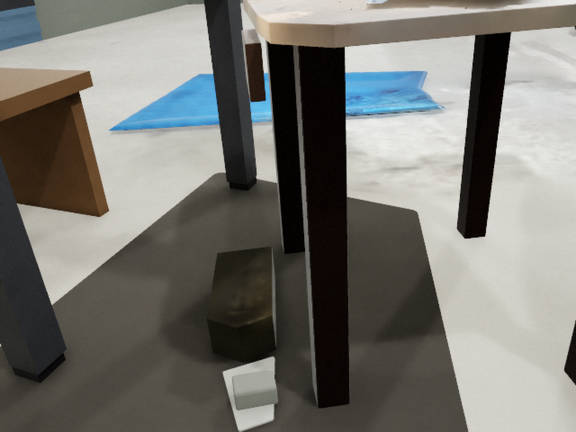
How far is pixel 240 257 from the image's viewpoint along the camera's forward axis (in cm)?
84.3

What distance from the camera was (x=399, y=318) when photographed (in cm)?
78.0

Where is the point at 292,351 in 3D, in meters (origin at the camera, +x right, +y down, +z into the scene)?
(0.007, 0.187, 0.732)

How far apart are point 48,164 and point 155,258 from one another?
0.359m

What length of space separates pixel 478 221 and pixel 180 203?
62.0cm

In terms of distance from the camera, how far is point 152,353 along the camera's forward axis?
0.747m

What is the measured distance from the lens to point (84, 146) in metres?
1.068

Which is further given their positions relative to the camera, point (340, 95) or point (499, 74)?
point (499, 74)

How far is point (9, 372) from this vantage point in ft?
2.403

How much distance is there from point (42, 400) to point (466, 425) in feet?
1.722

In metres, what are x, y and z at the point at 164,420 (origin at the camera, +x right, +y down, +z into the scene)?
(-0.149, 0.247, 0.640)

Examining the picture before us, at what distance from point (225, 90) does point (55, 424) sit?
2.322 ft

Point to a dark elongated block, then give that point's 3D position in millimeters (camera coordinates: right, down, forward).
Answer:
[238, 282], at (-74, 98, 784)

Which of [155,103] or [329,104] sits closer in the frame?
[329,104]

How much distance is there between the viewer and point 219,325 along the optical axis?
0.706m

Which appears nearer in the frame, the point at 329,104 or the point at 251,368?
the point at 329,104

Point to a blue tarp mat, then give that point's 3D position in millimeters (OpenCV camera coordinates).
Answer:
[385,85], at (349, -465, 1895)

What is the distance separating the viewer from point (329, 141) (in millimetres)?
484

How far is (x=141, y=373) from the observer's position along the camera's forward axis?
2.338 feet
